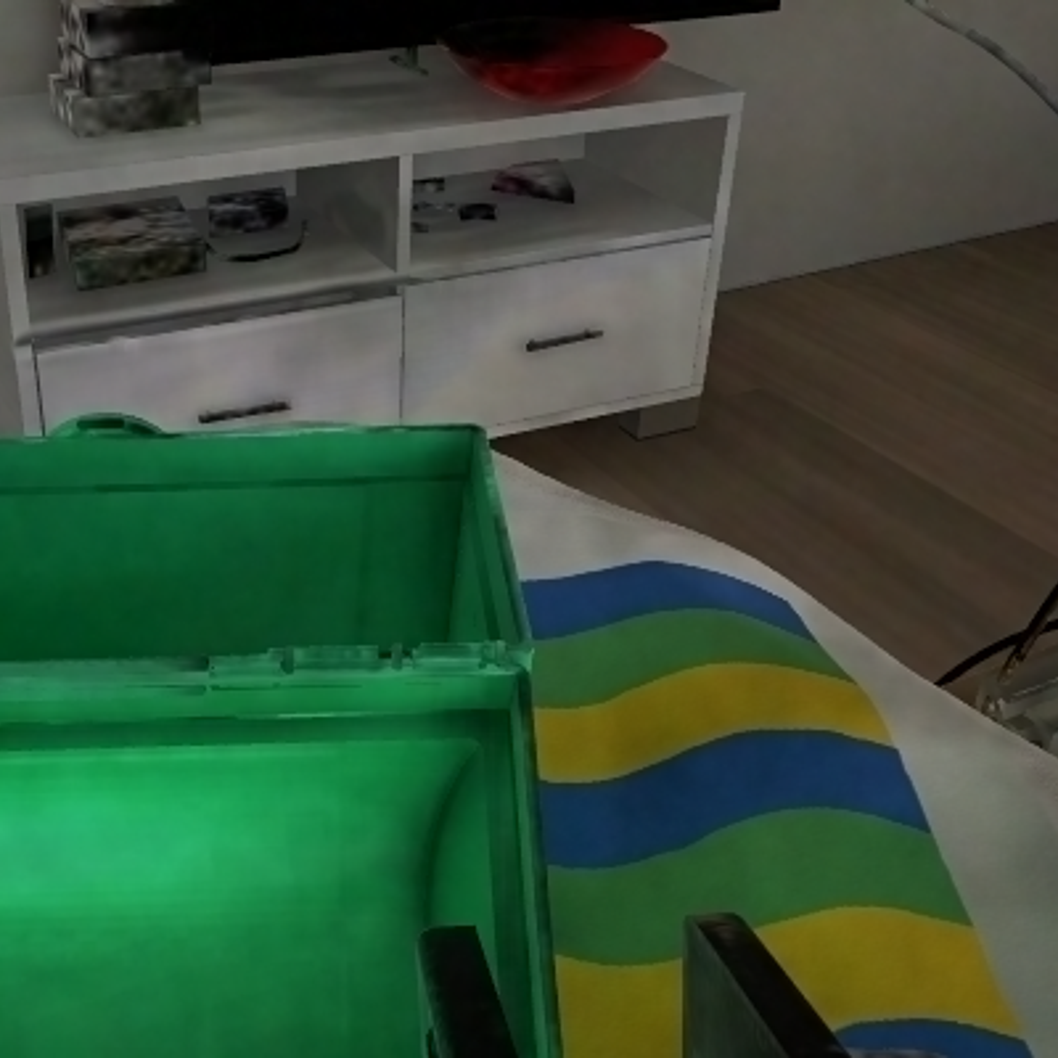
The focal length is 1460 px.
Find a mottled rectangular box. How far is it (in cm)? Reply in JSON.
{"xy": [99, 255], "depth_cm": 205.0}
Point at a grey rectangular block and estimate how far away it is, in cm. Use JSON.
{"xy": [191, 62], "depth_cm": 197.9}
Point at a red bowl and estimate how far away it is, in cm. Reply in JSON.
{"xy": [567, 72], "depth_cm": 201.6}
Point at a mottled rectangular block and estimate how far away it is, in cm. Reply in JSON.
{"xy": [146, 112], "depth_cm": 198.9}
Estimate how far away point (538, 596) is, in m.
0.323
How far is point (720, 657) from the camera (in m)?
0.300
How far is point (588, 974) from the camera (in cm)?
23.3
